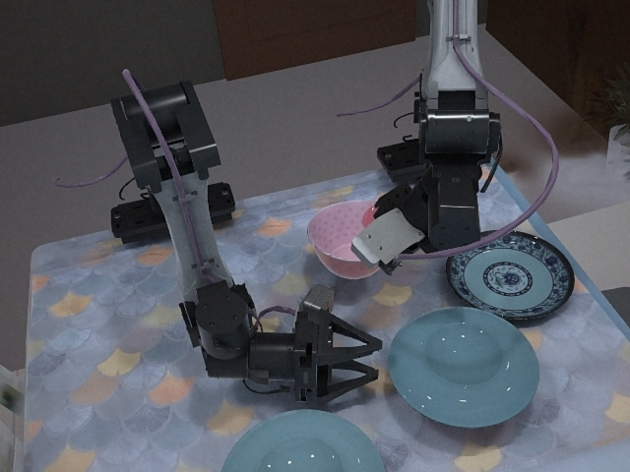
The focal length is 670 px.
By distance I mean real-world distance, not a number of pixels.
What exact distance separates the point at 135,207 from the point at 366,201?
1.268ft

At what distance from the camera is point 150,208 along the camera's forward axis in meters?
1.097

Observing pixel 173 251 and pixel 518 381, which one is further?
pixel 173 251

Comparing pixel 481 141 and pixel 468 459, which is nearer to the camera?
pixel 481 141

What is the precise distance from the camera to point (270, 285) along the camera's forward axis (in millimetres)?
1009

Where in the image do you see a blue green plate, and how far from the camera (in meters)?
[502,366], 0.784 meters

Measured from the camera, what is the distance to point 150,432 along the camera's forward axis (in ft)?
2.741

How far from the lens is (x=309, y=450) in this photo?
0.722 metres

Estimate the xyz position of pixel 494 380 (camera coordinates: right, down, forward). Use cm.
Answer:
(20.7, 16.6, 77.2)

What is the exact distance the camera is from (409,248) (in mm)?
853

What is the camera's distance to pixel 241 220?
112.7 centimetres

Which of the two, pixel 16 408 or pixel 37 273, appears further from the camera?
pixel 37 273

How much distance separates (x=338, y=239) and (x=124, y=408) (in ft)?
1.260

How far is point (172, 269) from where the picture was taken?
1050 millimetres

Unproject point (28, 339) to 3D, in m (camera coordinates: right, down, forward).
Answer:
(-0.413, 0.149, 0.964)

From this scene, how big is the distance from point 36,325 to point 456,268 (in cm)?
62.3

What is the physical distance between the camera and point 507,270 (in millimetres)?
990

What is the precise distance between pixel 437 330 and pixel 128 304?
0.463 m
